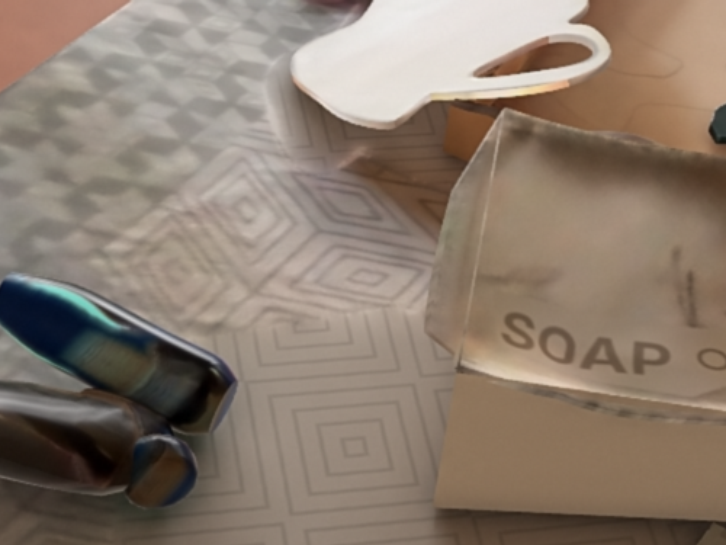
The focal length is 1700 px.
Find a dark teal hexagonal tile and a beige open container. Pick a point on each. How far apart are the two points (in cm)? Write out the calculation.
Dark teal hexagonal tile: pixel (723, 122), depth ≈ 81.3 cm
Beige open container: pixel (652, 343), depth ≈ 63.2 cm
Offset in the image plane ≈ 12.2 cm
Depth offset = 81.3 - 63.2 = 18.1 cm
Distance = sqrt(offset in the image plane^2 + depth offset^2) = sqrt(12.2^2 + 18.1^2) = 21.8 cm
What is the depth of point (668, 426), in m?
0.617
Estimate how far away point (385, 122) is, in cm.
76.6
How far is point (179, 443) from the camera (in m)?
0.629
